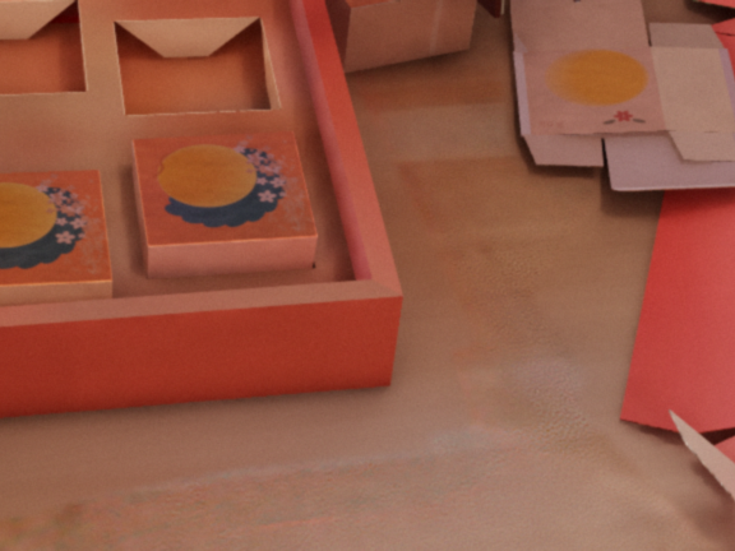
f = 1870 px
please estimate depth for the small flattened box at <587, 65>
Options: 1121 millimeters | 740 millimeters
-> 1121 millimeters
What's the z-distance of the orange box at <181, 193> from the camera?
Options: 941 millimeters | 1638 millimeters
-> 941 millimeters
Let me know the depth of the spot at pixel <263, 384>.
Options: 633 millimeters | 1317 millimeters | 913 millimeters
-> 913 millimeters
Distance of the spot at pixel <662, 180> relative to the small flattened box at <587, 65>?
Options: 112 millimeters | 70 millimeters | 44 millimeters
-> 112 millimeters
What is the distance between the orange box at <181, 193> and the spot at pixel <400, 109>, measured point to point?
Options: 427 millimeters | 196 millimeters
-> 196 millimeters
